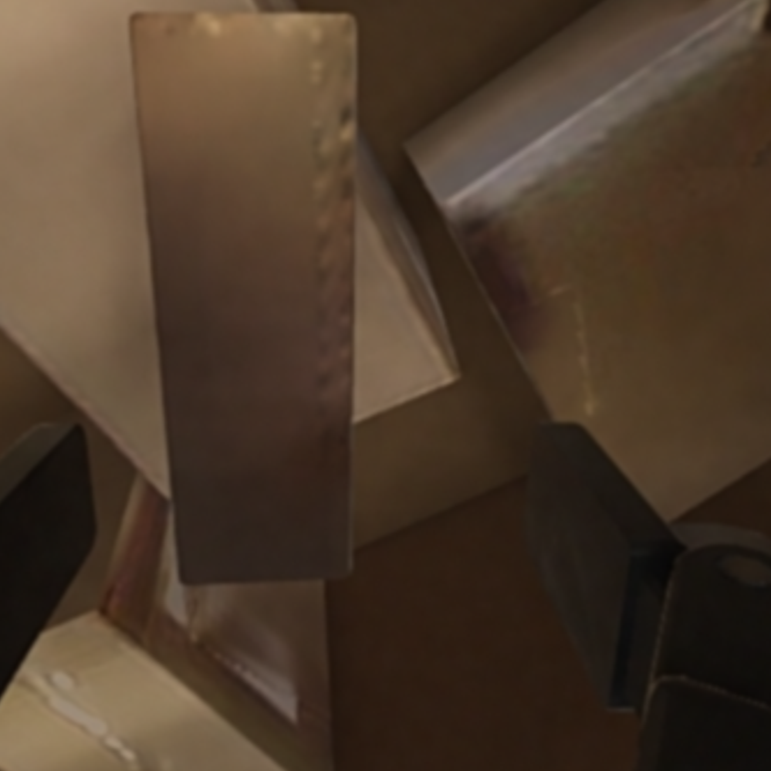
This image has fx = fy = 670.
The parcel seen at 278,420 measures 4.4 centimeters across.
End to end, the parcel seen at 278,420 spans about 12.9 centimeters.
